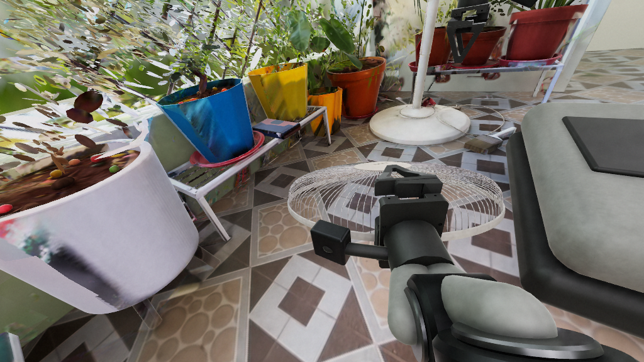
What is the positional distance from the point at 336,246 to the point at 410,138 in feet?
2.31

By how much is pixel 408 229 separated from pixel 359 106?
961 mm

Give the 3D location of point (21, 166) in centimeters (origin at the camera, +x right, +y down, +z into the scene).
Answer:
(-48.8, -2.3, 33.9)

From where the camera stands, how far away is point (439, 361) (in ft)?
0.28

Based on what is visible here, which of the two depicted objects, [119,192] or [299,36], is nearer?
[119,192]

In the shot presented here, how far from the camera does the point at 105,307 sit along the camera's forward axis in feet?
1.13

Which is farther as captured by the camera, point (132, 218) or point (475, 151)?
point (475, 151)

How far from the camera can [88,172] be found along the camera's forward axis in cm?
33.5

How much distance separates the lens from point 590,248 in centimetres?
24.1

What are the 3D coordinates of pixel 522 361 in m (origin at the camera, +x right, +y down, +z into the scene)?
(0.064, 0.057, 0.066)

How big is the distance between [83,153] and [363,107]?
39.34 inches

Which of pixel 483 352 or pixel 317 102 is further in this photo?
pixel 317 102

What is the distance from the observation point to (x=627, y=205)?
24.7 cm

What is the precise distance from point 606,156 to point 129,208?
0.71 metres

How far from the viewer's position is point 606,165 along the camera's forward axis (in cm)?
29.5

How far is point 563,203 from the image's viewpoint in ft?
0.94

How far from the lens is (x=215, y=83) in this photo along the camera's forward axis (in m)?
0.59
